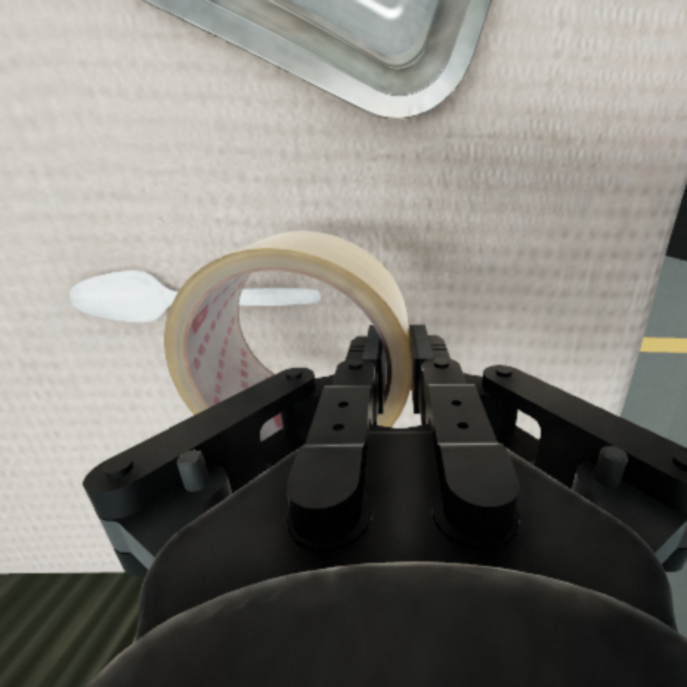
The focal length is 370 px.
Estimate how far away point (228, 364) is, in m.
0.169
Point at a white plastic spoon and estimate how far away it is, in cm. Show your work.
Pixel: (117, 288)
Edge pixels: (124, 271), (124, 320)
Size in pixels = 320 - 271 = 49 px
Real size ≈ 2.9 cm
Distance = focal length · real size / size in pixels = 370 · 2.9 / 49 = 21.9 cm
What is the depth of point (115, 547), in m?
0.076
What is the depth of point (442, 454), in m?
0.067
